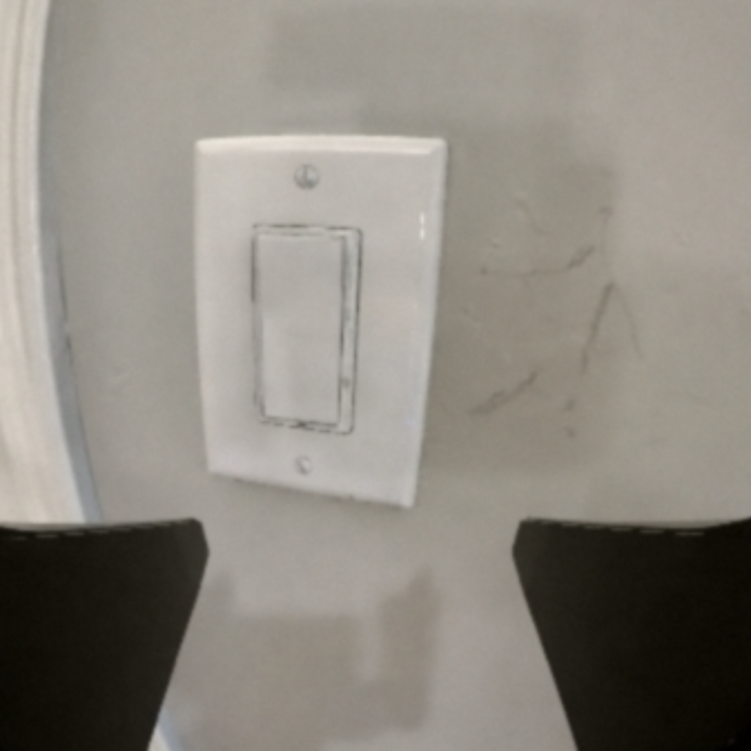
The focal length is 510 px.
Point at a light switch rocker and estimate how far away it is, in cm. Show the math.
Position in the image: (301, 337)
Edge pixels: (263, 329), (343, 329)
Apparent size = 343 - 263 = 80 px
Physical size ≈ 2.6 cm
Distance from the camera = focal length × physical size / apparent size = 510 × 2.6 / 80 = 16.6 cm
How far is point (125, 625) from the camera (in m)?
0.07
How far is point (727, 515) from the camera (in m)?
0.15
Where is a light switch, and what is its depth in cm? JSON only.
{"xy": [382, 264], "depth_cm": 14.5}
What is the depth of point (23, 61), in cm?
13.6
